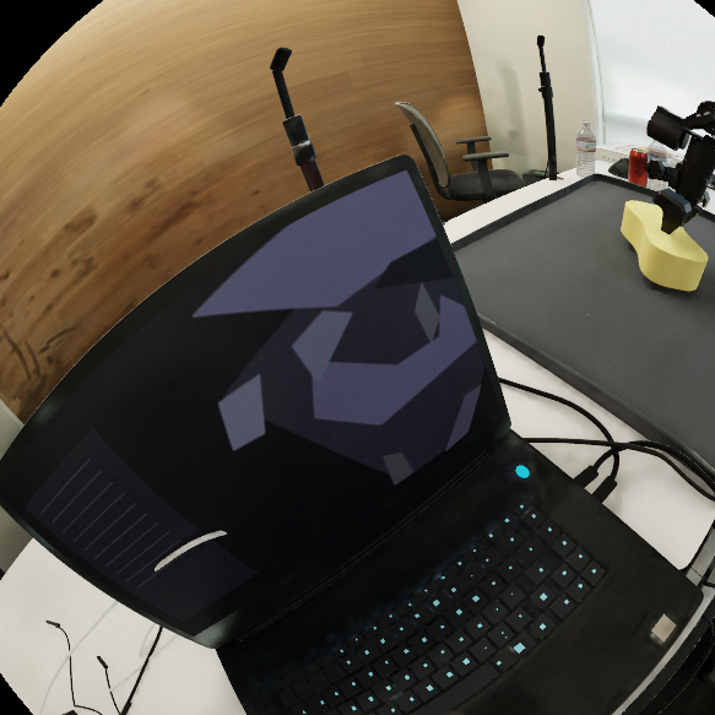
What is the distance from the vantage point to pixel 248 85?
4.526ft

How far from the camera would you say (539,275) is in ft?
1.70

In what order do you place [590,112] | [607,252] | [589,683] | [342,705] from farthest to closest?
[590,112], [607,252], [342,705], [589,683]

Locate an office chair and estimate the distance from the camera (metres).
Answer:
(492, 189), 1.589 metres

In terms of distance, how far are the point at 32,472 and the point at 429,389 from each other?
12.28 inches

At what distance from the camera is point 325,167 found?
1869mm

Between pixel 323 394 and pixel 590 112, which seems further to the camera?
pixel 590 112

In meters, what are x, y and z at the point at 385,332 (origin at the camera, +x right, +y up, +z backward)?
(0.019, 0.017, -0.231)

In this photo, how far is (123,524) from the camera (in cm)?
18.4

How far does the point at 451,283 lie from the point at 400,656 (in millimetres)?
307

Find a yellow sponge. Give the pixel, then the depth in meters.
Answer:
(689,263), 0.331 meters

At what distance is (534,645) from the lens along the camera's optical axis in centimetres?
16.6

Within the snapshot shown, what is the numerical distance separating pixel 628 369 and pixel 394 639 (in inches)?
16.25

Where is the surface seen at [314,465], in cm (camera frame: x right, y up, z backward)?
(-3.2, -7.7, -23.4)

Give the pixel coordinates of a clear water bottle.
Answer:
[590,144]

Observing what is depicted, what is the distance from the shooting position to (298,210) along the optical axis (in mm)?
190

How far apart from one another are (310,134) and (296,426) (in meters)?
2.05

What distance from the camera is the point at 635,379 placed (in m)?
0.32

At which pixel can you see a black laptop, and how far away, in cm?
[355, 326], 22.2 cm

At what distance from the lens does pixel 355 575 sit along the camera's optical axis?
265 millimetres

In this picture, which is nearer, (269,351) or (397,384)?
(269,351)
